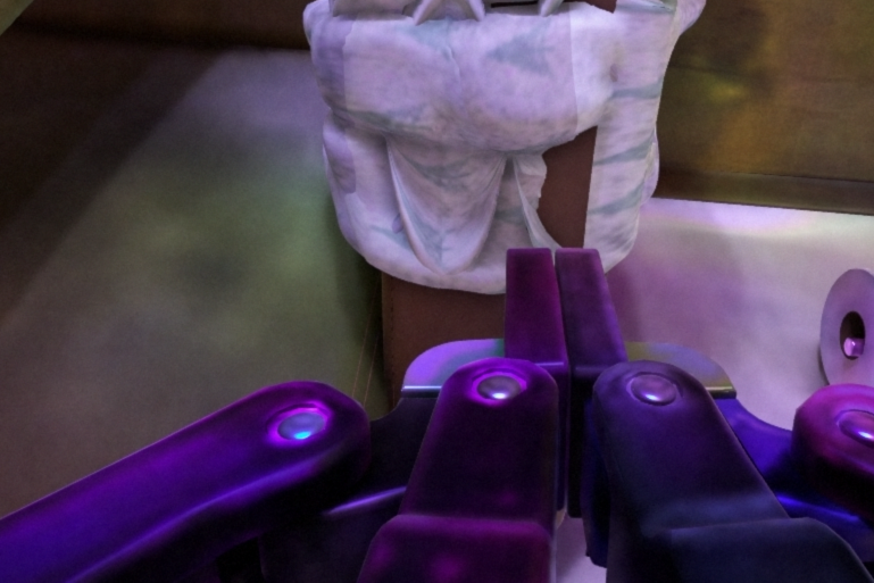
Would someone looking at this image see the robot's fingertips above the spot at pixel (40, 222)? Nope
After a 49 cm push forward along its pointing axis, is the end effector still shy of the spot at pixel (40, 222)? Nope
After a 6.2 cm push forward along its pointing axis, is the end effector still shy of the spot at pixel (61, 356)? Yep
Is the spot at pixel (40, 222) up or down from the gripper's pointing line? down
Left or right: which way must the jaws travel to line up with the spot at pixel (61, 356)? left
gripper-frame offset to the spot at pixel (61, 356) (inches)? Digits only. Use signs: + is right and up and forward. (-8, -4, 6)
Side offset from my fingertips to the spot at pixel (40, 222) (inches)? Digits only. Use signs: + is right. -10
